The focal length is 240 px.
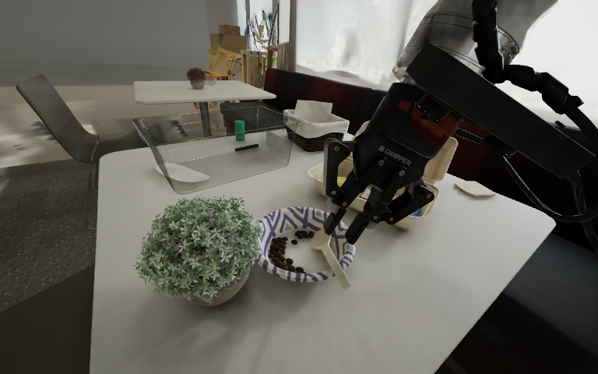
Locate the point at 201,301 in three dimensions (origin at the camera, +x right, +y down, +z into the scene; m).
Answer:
(-0.104, 0.122, 0.254)

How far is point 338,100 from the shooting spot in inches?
66.10

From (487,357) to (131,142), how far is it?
199.1 cm

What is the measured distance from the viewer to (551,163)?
0.535ft

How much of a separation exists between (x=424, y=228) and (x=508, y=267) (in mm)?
124

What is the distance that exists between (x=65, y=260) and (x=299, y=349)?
154.5 centimetres

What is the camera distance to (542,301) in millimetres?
607

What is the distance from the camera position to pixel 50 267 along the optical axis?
46.18 inches

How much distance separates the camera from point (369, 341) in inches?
10.13

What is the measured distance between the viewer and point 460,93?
141 mm

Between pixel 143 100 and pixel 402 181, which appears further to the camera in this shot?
pixel 143 100

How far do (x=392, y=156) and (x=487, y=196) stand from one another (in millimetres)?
449

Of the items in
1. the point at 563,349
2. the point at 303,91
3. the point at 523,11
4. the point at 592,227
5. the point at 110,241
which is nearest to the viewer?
the point at 523,11

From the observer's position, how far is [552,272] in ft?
2.275

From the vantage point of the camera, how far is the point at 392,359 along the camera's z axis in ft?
0.799

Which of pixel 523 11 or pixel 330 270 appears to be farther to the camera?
pixel 330 270

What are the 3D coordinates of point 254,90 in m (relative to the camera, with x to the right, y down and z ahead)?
(-0.303, -0.652, 1.623)
